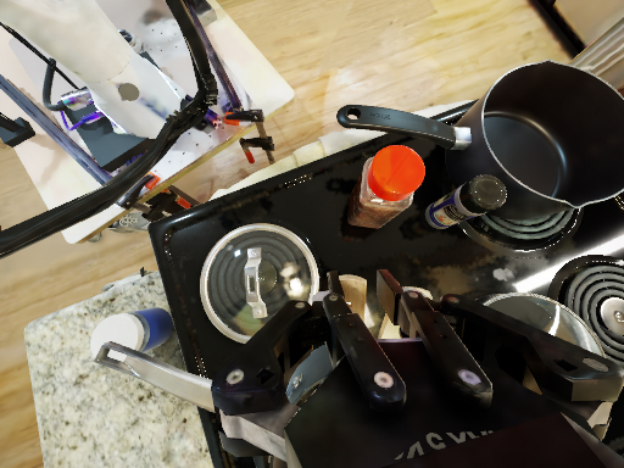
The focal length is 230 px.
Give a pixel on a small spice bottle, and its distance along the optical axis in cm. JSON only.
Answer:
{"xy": [441, 215], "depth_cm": 33.1}

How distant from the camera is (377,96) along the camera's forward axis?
1467mm

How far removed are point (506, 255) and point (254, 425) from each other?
441 mm

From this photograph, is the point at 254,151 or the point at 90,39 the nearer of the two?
the point at 90,39

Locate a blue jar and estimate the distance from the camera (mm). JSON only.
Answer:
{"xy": [149, 317], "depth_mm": 348}

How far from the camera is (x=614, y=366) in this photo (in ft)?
0.242

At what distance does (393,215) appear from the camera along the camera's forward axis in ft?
0.949

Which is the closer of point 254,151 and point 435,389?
point 435,389

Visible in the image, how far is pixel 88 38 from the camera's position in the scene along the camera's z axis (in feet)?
1.133

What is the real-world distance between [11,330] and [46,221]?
6.298ft

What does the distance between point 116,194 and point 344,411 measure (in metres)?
0.124

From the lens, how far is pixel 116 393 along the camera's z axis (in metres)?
0.373

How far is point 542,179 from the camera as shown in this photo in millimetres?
370

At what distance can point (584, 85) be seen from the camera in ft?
1.041

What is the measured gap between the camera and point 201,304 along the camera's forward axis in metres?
0.347

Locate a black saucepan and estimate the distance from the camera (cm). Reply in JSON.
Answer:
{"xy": [550, 144], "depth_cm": 38.1}

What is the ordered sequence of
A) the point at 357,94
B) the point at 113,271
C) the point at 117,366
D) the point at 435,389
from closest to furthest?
the point at 435,389
the point at 117,366
the point at 113,271
the point at 357,94

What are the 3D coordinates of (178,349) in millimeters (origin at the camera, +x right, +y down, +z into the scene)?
(-228, 197, 386)

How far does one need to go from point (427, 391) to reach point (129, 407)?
0.505 meters

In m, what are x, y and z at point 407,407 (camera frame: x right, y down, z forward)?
(0.028, 0.050, 0.065)
